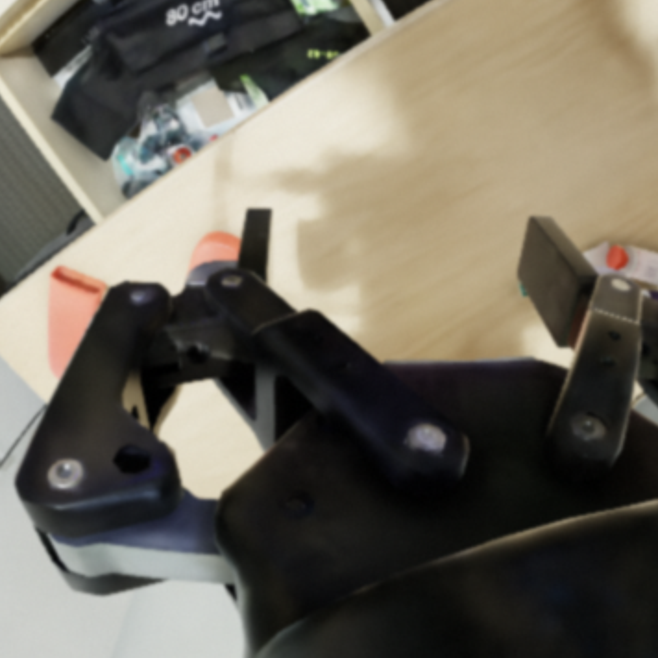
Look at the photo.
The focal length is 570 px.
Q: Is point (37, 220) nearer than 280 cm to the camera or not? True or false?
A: true
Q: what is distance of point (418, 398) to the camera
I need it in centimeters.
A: 8.4
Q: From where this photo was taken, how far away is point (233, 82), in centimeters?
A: 48.1
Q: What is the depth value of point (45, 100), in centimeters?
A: 48.3
